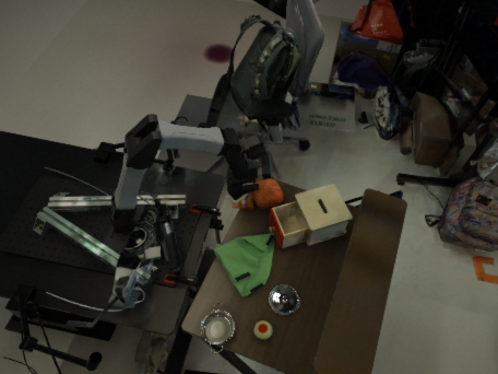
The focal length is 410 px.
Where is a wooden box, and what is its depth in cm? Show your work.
Position in the image: (320, 212)
Edges: (268, 230), (346, 206)
Size in the image = √((346 − 268)² + (230 − 206)²) = 82 px
Actual size ≈ 27.2 cm
Distance from the camera = focal length × actual size / size in the image = 410 × 27.2 / 82 = 136.0 cm
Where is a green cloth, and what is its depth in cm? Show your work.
Position in the image: (241, 259)
Edges: (227, 274), (273, 247)
Size in the image = √((273 − 227)² + (274 − 247)²) = 53 px
Actual size ≈ 18.3 cm
Distance from the camera = focal length × actual size / size in the image = 410 × 18.3 / 53 = 141.6 cm
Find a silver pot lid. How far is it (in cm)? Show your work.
Position in the image: (283, 302)
Edges: (268, 299), (300, 299)
Size in the image = 300 − 268 = 32 px
Actual size ≈ 10.0 cm
Distance from the camera = focal length × actual size / size in the image = 410 × 10.0 / 32 = 128.1 cm
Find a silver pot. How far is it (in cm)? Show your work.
Position in the image: (216, 331)
Edges: (207, 341), (229, 314)
Size in the image = √((229 − 207)² + (341 − 314)²) = 35 px
Actual size ≈ 9.8 cm
Distance from the camera = focal length × actual size / size in the image = 410 × 9.8 / 35 = 114.8 cm
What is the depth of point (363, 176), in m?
2.514
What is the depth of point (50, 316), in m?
1.737
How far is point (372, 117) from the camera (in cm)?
282.4
